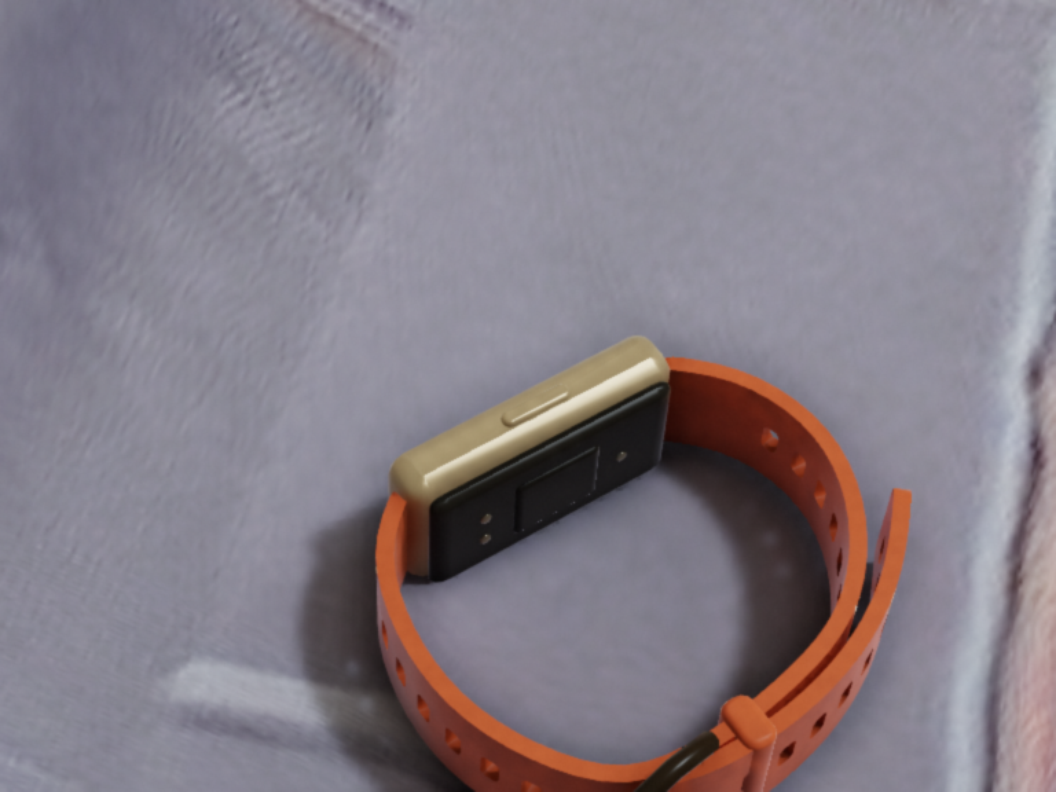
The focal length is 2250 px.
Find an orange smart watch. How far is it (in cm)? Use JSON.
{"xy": [473, 508], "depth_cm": 30.6}
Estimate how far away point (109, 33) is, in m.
0.38
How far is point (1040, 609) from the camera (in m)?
0.32
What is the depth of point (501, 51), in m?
0.38
